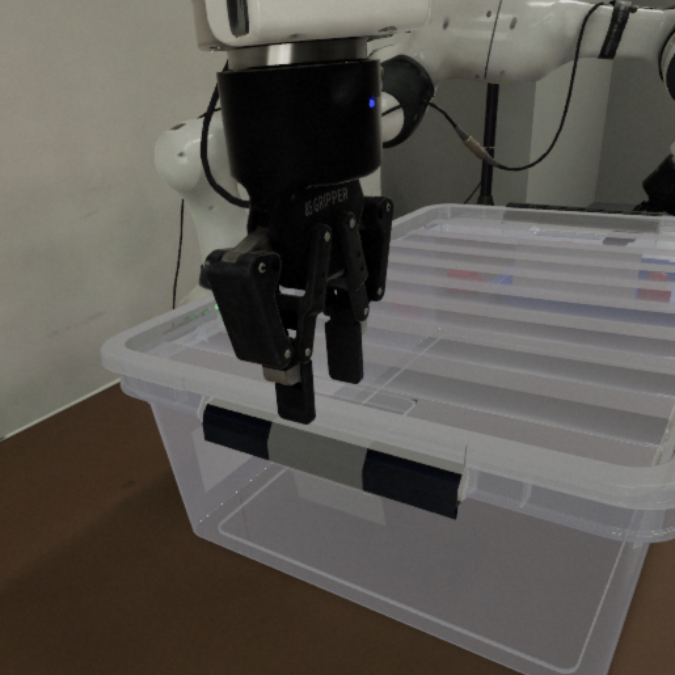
(1) So how far is pixel column 662, row 598 from pixel column 311, row 113, in cm? Reply in plain English.
Solution: Looks like 41.4cm.
(2) Tell me how far it is between pixel column 347, row 216 and pixel column 658, row 24. Report lengths in cm. Reply in plain English.
Solution: About 79.7cm apart.
(3) Find the depth of pixel column 662, row 598. Report lengths in cm. Reply in plain English.
Solution: The depth is 46.1cm.
